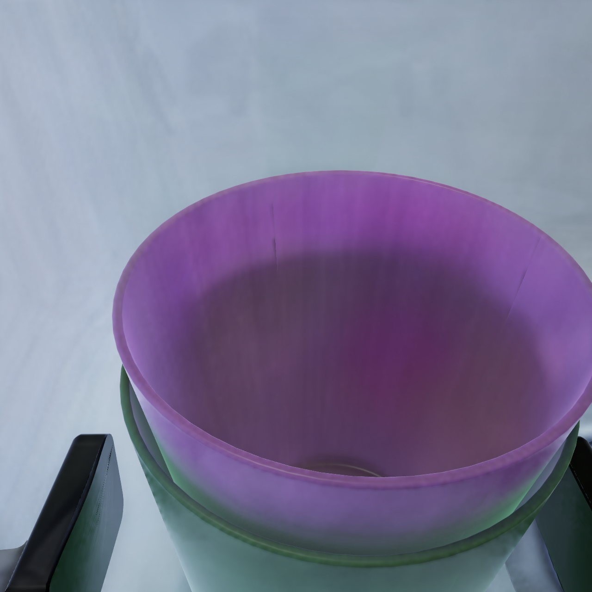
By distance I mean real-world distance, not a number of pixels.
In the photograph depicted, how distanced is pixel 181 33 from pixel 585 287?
0.538 feet

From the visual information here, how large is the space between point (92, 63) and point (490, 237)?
0.153 meters

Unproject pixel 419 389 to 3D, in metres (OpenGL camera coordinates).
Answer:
(0.028, -0.021, -0.154)

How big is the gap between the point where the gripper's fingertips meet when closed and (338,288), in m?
0.031

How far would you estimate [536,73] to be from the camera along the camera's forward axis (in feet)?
0.736

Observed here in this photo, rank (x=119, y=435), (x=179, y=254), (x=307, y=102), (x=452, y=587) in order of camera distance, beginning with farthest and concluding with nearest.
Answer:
(x=307, y=102)
(x=119, y=435)
(x=179, y=254)
(x=452, y=587)

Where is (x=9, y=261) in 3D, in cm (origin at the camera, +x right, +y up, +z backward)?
(-9.0, 1.1, -21.0)

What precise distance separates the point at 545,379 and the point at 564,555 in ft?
0.114

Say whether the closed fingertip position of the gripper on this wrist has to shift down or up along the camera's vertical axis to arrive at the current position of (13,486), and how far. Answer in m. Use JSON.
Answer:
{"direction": "down", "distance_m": 0.024}

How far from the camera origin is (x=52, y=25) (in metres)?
0.211

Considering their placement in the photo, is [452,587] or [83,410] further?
[83,410]

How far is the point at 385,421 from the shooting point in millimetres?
163

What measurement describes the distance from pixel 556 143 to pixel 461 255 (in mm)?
125

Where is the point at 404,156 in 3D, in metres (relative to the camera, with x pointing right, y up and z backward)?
(0.039, 0.050, -0.241)

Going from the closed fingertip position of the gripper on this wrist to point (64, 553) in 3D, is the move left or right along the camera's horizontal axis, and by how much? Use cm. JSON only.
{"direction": "left", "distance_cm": 4.3}

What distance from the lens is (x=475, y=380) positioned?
14.0cm

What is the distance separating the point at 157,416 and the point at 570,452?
0.202ft

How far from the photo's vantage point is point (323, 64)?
225mm

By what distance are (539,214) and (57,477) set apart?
19.7cm

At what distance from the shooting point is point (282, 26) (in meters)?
0.219

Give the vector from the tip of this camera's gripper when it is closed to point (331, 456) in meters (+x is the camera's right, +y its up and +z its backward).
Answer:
(0.003, -0.012, -0.025)

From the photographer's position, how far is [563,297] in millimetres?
114

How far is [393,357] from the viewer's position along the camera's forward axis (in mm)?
155

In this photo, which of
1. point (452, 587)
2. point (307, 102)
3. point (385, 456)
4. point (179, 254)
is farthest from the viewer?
point (307, 102)

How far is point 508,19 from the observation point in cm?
21.6

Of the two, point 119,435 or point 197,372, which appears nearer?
point 197,372
